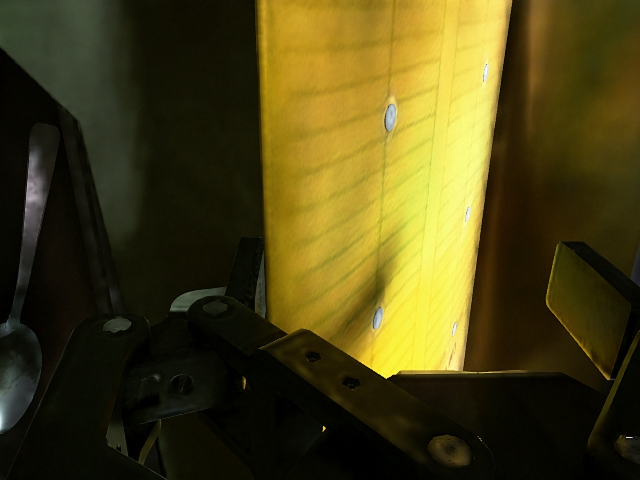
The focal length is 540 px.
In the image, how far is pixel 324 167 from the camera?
146mm

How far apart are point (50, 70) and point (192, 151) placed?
0.177 ft

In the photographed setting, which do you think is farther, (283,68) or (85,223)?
(85,223)

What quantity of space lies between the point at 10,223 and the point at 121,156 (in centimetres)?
12.1

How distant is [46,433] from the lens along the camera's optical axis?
0.258ft

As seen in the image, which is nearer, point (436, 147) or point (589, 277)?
point (589, 277)

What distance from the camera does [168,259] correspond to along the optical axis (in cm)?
20.9

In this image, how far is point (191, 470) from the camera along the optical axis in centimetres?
25.3

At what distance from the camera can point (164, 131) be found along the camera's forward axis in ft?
0.628

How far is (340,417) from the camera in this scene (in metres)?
0.079

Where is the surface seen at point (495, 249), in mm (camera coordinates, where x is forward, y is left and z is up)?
(349, -113, -6)

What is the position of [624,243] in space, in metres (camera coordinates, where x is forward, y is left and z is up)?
(0.275, -0.153, -0.002)

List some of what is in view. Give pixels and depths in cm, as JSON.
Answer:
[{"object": "spoon", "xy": [20, 340], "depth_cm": 28.9}]

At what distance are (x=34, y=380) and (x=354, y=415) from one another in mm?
275

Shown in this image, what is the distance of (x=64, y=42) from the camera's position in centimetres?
16.3

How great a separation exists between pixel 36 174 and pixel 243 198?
4.44 inches

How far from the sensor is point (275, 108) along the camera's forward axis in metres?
0.122

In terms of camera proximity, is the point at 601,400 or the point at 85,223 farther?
the point at 85,223
